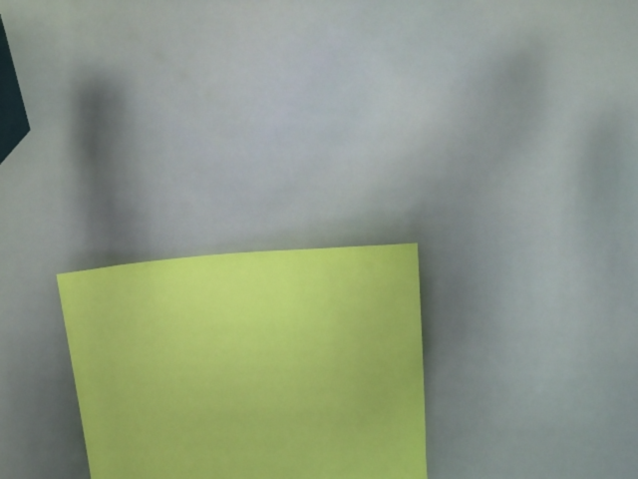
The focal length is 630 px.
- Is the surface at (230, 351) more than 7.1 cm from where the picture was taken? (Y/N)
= Y.
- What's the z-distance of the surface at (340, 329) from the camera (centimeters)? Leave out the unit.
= 13.9
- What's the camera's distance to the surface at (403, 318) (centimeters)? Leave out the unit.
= 13.7
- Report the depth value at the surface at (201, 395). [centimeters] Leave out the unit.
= 14.0
